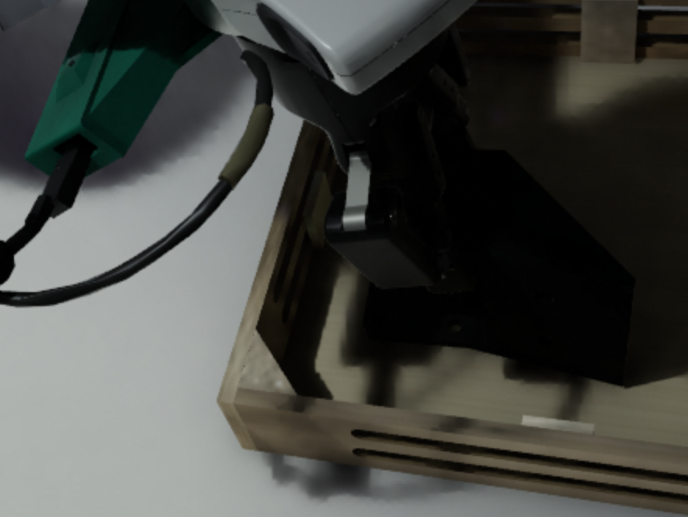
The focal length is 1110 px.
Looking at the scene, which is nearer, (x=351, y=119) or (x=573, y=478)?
(x=351, y=119)

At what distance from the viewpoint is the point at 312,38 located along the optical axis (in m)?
0.324

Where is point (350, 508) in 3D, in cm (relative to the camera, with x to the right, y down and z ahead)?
(0.3, 11.8, 52.8)

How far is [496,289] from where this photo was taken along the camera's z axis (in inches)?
19.91

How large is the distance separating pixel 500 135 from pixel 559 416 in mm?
178

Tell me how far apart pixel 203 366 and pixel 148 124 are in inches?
7.21

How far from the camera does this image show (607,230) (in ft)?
1.937

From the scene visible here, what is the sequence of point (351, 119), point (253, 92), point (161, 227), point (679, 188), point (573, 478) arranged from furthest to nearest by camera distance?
point (253, 92), point (161, 227), point (679, 188), point (573, 478), point (351, 119)

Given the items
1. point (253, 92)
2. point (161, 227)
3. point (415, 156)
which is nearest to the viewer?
point (415, 156)

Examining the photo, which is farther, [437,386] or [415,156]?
[437,386]

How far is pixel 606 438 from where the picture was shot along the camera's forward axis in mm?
473

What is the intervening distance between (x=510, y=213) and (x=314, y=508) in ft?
0.551

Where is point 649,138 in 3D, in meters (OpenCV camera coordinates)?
(0.167, -0.066, 0.620)

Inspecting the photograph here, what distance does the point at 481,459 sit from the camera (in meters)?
0.502

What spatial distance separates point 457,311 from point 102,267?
0.684 feet

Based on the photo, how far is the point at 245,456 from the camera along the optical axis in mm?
552

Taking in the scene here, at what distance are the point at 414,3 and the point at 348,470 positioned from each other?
0.918 ft

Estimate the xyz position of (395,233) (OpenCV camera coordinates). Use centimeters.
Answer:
(1.9, -0.9, 41.7)

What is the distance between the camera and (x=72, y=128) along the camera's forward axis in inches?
14.97

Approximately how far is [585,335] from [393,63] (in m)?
0.223

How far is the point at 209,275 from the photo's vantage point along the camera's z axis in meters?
0.618

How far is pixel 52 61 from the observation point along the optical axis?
0.740 m

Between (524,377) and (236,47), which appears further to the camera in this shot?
(236,47)
